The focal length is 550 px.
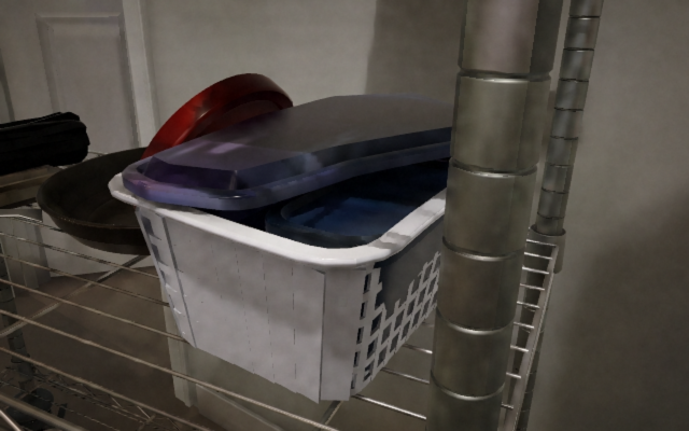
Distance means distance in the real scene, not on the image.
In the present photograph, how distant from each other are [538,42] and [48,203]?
49.3 centimetres

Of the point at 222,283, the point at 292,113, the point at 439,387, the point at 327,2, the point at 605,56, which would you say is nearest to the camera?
the point at 439,387

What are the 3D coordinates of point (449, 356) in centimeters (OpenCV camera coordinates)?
(3.4, 4.5, 17.8)

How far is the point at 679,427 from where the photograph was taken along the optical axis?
2.157 ft

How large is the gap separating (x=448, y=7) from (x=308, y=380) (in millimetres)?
518

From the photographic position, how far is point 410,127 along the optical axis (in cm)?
38.3

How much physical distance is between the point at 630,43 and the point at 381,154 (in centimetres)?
37.7

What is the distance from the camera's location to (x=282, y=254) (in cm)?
24.9

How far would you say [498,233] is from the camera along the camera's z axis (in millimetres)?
157

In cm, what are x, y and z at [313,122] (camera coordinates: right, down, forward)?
(-2.2, -6.6, 39.6)

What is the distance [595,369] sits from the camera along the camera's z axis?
69.7 cm

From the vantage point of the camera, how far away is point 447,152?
1.207 ft

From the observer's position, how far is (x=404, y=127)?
1.256 ft

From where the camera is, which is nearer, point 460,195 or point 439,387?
point 460,195

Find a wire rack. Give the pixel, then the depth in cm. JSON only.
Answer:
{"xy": [463, 363], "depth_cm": 17.5}

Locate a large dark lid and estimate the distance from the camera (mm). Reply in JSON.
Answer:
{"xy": [401, 124], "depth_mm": 392}

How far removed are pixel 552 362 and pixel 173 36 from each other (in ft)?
2.626

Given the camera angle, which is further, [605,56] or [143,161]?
[605,56]

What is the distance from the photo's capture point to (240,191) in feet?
0.920
